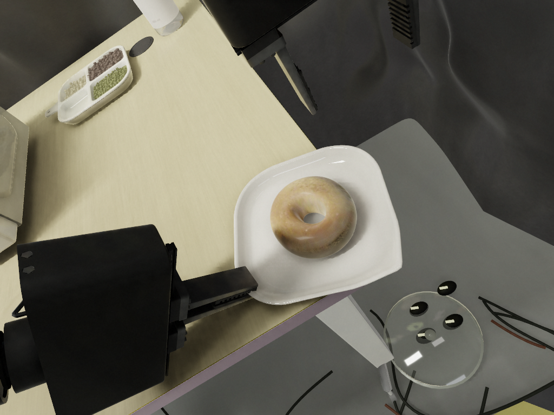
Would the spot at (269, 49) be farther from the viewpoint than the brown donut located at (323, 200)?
no
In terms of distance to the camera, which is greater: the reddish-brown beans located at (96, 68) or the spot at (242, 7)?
the reddish-brown beans located at (96, 68)
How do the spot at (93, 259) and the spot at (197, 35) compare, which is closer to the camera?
the spot at (93, 259)
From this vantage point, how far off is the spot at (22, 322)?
20.7 centimetres
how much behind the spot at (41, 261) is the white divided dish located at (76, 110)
47.8 centimetres
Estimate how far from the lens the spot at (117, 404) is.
31.0 centimetres
